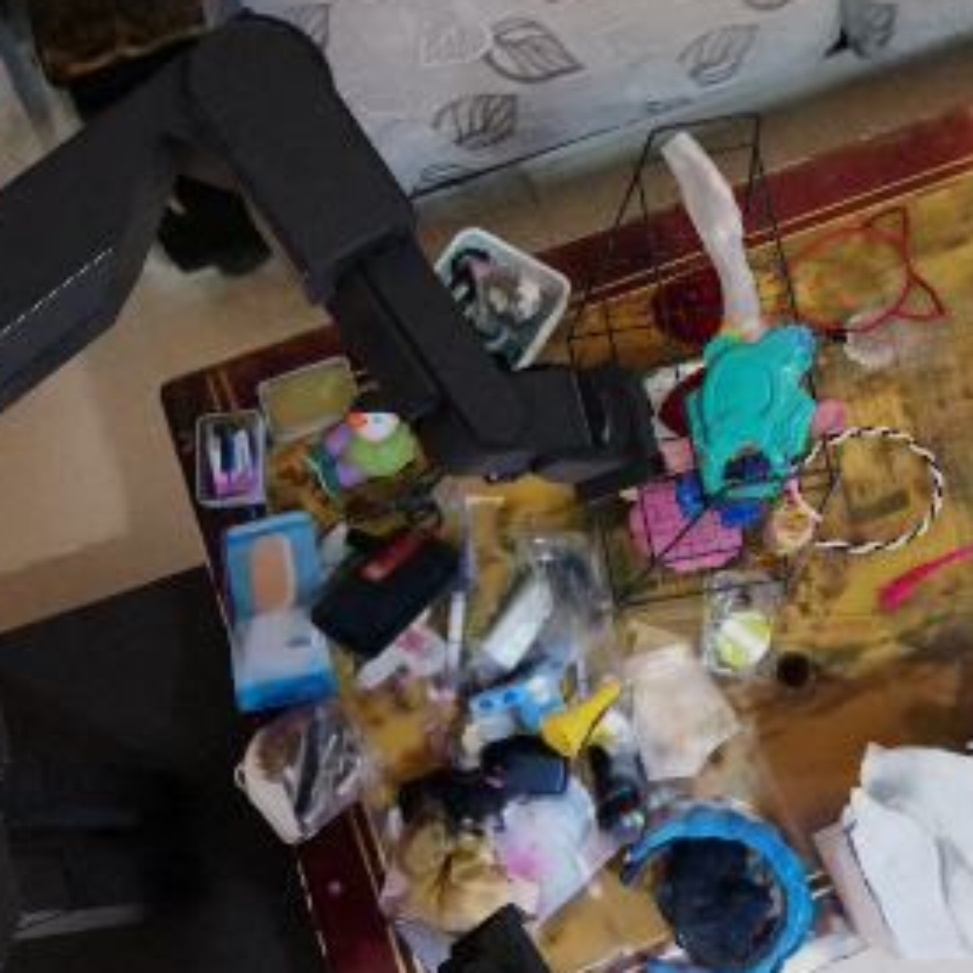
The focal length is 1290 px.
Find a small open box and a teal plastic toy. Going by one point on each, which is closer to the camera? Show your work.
Small open box: pixel (243, 453), depth ≈ 134.9 cm
Teal plastic toy: pixel (743, 383), depth ≈ 94.3 cm
Compare the depths: 94.3 < 134.9
Closer: teal plastic toy
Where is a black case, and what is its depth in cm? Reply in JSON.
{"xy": [355, 610], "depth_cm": 122.5}
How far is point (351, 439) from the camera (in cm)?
131.1
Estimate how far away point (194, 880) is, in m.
1.44
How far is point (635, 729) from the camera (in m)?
1.26
